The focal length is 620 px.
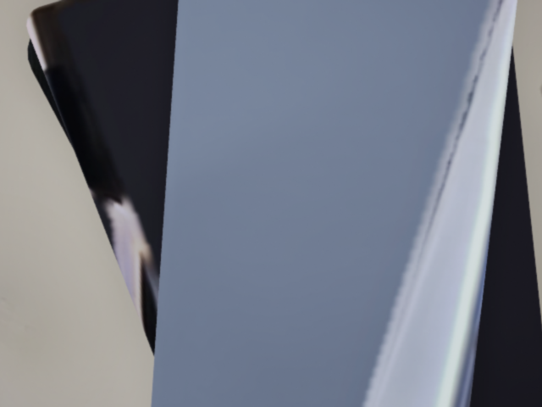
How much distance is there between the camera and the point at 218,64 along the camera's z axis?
11.8 cm

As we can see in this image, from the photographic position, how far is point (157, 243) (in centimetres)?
13.6

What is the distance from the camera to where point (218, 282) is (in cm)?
12.7

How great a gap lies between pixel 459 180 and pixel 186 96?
55 millimetres

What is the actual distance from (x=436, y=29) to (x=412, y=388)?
7.3cm

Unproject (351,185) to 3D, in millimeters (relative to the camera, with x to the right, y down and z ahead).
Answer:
(16, -4, 122)

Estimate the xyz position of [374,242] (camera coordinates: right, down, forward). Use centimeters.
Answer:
(2.1, 0.8, 12.4)

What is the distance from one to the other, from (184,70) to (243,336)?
0.055 meters

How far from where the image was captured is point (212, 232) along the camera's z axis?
0.125 metres

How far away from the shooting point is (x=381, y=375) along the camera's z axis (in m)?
0.130

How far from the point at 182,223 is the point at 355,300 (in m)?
0.038

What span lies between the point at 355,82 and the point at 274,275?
4.1 centimetres

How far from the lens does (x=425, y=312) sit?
12.6 cm

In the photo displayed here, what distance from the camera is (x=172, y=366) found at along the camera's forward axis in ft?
0.432

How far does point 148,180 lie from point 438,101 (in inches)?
2.41

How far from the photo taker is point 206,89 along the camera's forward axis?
119 mm

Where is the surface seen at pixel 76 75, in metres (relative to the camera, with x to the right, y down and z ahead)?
(-0.040, -0.026, 0.129)

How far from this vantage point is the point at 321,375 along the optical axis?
0.428ft
